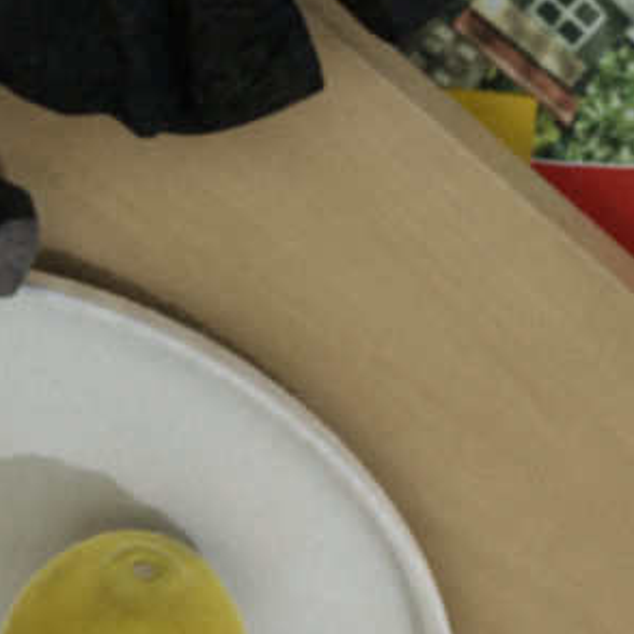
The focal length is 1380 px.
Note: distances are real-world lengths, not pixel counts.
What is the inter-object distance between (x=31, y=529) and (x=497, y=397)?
141mm

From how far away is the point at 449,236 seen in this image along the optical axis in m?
0.325

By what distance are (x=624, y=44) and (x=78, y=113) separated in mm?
127

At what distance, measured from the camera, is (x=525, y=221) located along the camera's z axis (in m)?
0.319

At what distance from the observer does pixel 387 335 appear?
34.3 centimetres

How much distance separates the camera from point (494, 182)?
315mm

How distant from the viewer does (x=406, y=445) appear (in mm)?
360

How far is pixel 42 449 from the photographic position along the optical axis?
1.239 feet

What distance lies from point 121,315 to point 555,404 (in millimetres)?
109

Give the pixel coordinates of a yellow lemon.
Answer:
(145, 626)

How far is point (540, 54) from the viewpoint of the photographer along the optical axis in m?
0.328

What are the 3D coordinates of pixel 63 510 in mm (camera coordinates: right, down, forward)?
(-71, 54, 388)

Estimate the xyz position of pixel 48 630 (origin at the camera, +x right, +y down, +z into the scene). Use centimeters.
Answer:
(-6.6, 7.7, 33.9)

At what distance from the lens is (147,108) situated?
28.1 centimetres
